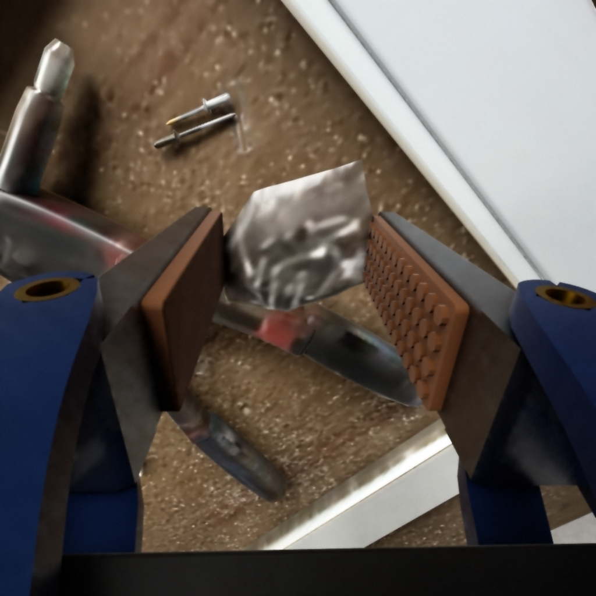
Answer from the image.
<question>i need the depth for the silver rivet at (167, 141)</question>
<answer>The depth is 15.7 cm.</answer>
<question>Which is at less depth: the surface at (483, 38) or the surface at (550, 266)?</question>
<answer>The nearer one is the surface at (483, 38).</answer>
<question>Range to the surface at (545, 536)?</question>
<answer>About 4.3 cm from the camera.</answer>
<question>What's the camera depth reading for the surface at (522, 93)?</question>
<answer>Somewhere near 13.8 cm.</answer>
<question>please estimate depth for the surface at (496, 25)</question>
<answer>Roughly 12.8 cm from the viewpoint.</answer>
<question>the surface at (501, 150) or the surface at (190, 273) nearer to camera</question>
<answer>The surface at (190, 273) is closer.</answer>
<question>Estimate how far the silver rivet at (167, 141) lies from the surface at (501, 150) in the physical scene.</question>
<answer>~14.3 cm</answer>
